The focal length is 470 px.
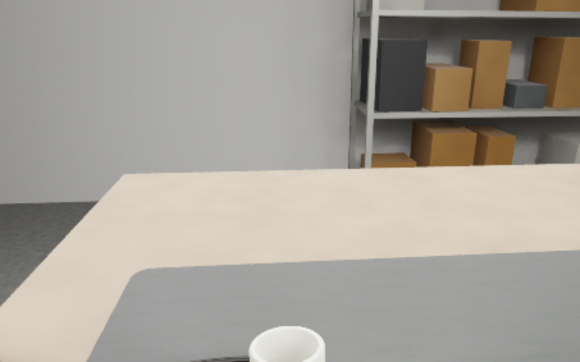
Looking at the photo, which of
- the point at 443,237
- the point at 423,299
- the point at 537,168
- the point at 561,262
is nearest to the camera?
the point at 423,299

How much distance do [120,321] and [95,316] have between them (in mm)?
22

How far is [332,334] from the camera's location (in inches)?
11.26

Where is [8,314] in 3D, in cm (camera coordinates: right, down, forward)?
(-18.7, 9.0, 32.0)

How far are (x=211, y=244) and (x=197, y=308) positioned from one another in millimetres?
105

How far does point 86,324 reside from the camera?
306 millimetres

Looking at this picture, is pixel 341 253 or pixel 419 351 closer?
pixel 419 351

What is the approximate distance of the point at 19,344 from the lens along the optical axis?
28.8cm

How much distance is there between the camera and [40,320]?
312 mm

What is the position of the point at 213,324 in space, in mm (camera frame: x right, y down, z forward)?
(-49, 93, 300)

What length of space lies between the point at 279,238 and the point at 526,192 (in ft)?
1.021

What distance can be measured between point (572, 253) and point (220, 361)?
1.008 feet

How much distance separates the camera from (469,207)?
494mm

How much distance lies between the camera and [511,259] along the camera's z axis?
1.236 feet

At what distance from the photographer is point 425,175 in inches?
23.85

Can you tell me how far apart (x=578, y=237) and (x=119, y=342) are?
39.6 centimetres

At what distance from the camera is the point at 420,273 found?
35.7 cm

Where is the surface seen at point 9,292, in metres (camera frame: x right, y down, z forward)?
(-1.037, 0.420, 1.787)

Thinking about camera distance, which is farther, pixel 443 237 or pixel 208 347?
pixel 443 237

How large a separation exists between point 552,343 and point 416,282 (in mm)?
99

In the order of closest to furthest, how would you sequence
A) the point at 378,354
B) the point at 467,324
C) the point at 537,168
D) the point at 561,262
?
the point at 378,354 < the point at 467,324 < the point at 561,262 < the point at 537,168

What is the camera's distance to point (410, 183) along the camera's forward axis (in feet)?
1.890
